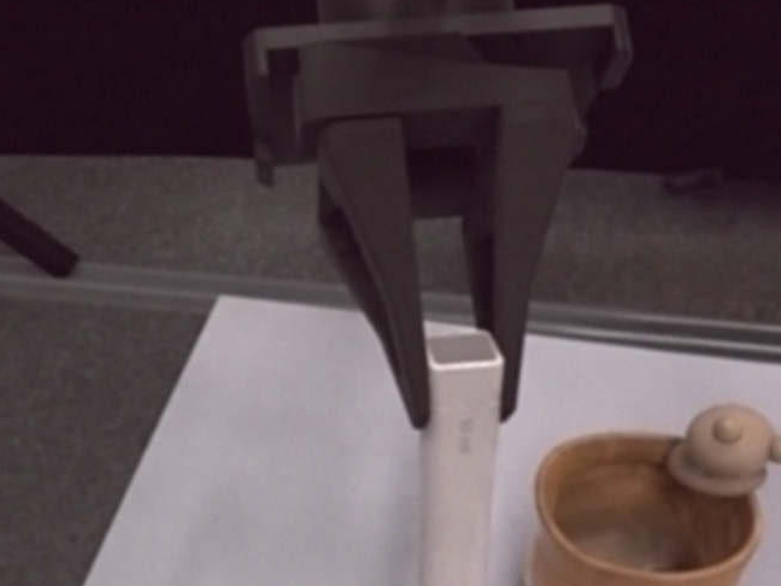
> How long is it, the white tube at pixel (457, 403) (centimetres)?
6.4 cm.
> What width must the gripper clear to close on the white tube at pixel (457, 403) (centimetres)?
2.2 cm.
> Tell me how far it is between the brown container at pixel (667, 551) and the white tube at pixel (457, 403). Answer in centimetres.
19.4 cm.
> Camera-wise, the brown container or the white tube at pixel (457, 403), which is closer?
The white tube.
